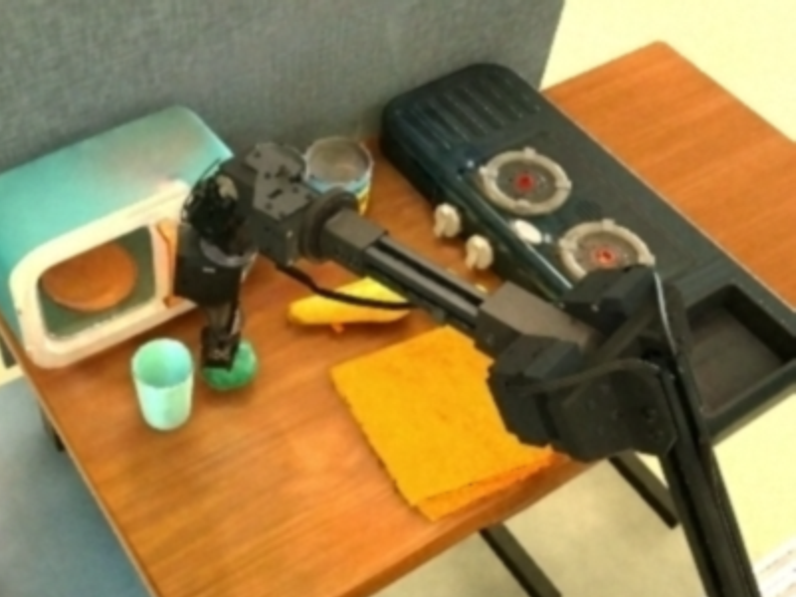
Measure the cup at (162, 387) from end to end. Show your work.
Physical size ≈ 7.8 cm
Edge pixels: (162, 338), (162, 429)
Apparent size = 429 - 338 = 91 px
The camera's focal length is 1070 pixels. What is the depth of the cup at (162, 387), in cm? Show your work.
Distance = focal length * physical size / apparent size = 1070 * 7.8 / 91 = 91.7 cm
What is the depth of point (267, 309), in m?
0.980
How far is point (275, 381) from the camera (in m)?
0.931
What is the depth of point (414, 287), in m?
0.616
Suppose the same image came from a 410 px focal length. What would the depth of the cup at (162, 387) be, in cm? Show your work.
Distance = focal length * physical size / apparent size = 410 * 7.8 / 91 = 35.1 cm
